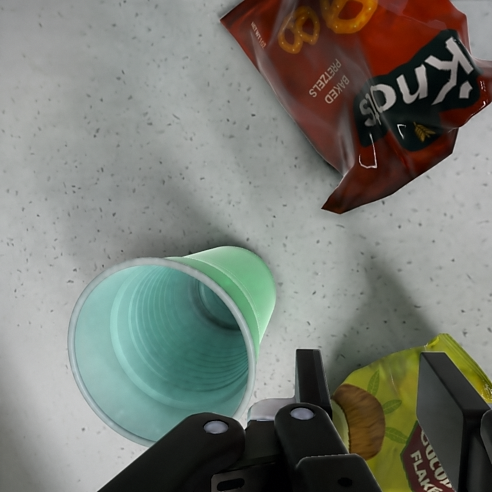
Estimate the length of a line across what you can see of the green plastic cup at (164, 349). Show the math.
Real size ~ 9.3 cm
Edges: (69, 362), (262, 336)
Apparent size = sqrt((262 - 69)**2 + (362 - 336)**2) = 195 px
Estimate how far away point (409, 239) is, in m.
0.331
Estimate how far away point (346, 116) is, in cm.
28.9
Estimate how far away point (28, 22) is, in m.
0.372
